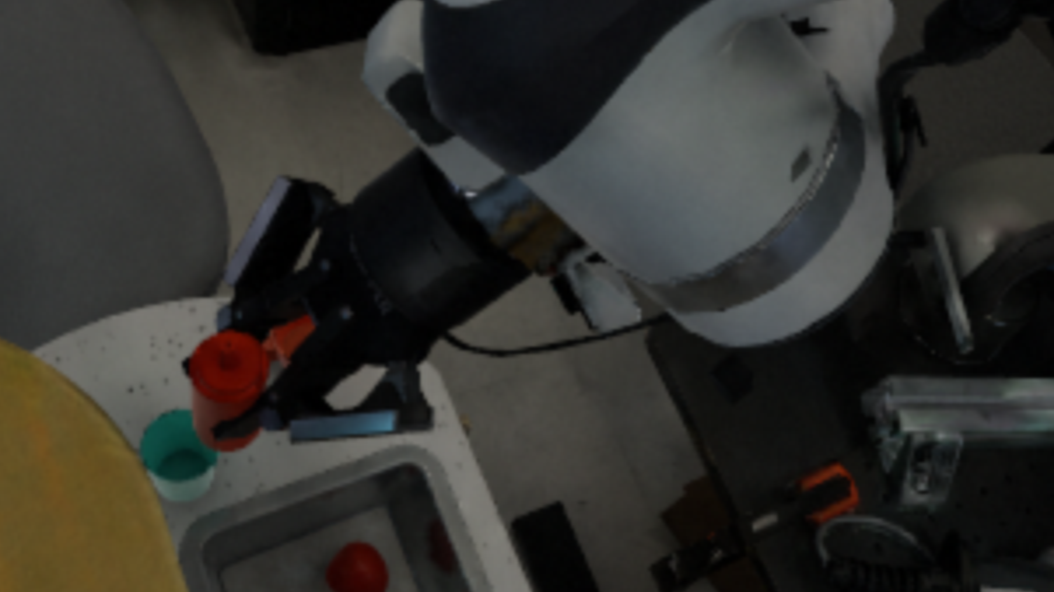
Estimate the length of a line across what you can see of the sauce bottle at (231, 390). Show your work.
Physical size ≈ 3.1 cm
Endpoints: (192, 390), (266, 390)
Apparent size = 266 − 192 = 74 px
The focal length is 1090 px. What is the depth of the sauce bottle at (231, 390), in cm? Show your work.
Depth = focal length × physical size ÷ apparent size = 1090 × 3.1 ÷ 74 = 45.7 cm
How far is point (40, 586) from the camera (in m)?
0.33
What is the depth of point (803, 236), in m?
0.34
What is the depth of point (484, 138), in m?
0.31
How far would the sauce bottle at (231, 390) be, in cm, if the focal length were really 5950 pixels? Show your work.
Depth = focal length × physical size ÷ apparent size = 5950 × 3.1 ÷ 74 = 249.3 cm
